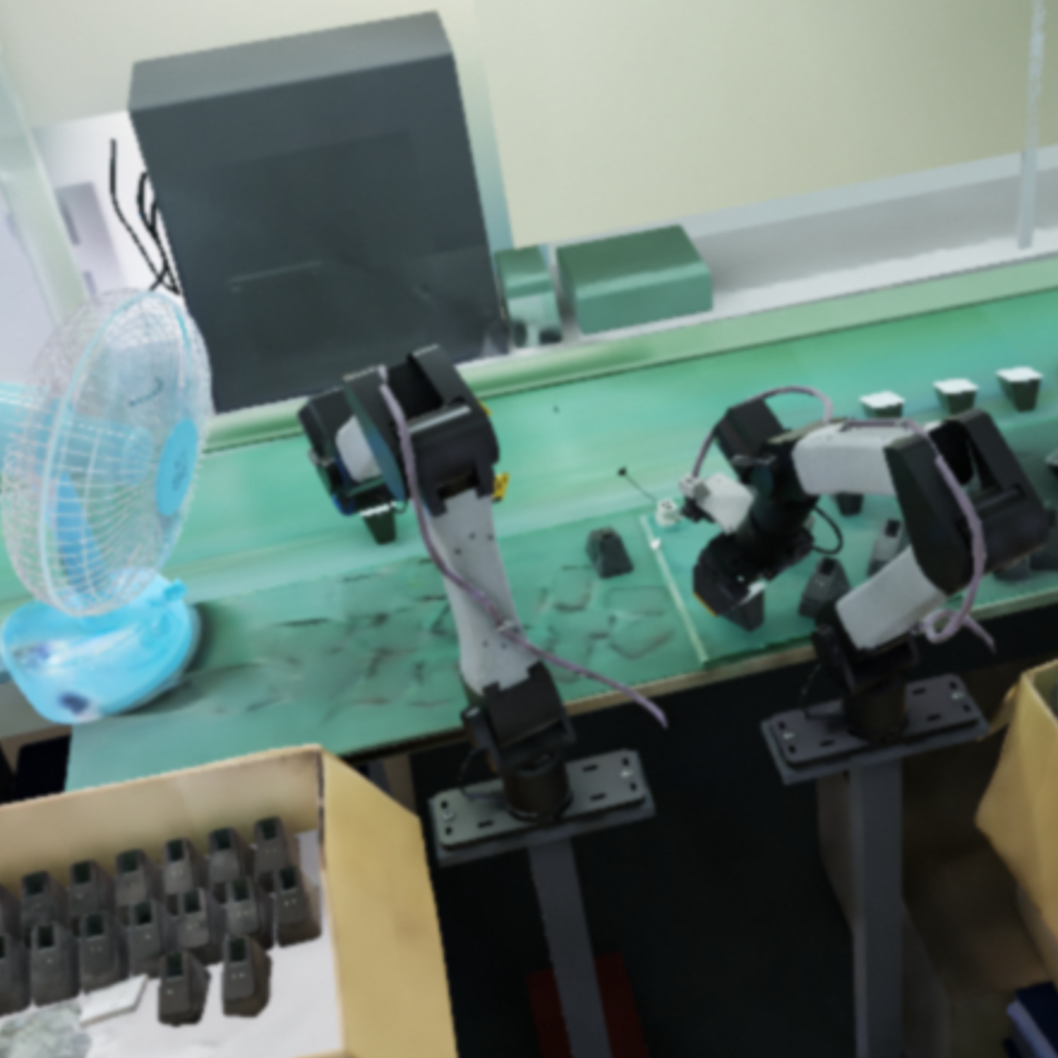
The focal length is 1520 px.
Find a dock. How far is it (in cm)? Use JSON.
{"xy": [10, 984], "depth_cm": 134.8}
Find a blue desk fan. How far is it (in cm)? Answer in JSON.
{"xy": [123, 656], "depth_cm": 164.0}
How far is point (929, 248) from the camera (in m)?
2.33
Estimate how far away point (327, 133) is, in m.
1.94
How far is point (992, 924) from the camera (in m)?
1.81
